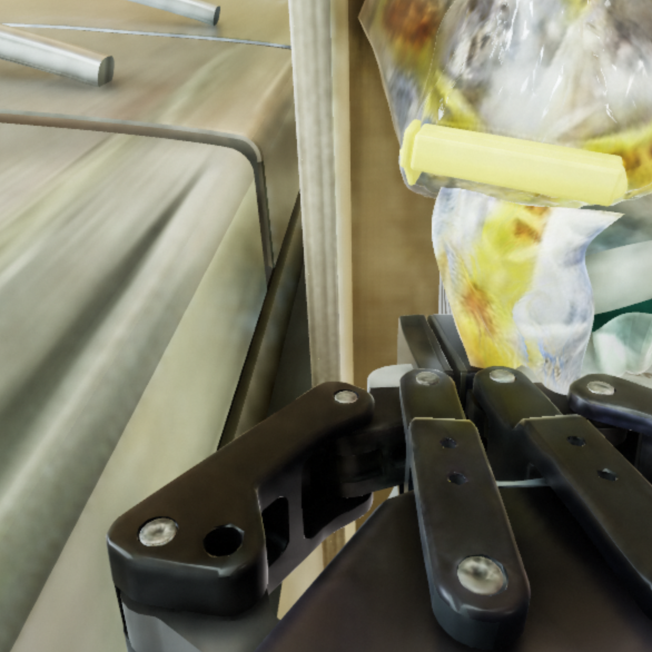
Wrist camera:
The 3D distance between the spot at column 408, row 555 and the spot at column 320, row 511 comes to 40 millimeters.
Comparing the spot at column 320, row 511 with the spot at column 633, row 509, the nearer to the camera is the spot at column 633, row 509.
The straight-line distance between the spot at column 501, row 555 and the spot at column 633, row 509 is 23 millimeters.
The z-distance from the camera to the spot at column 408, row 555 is 83 millimeters.
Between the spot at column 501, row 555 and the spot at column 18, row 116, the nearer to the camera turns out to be the spot at column 501, row 555.
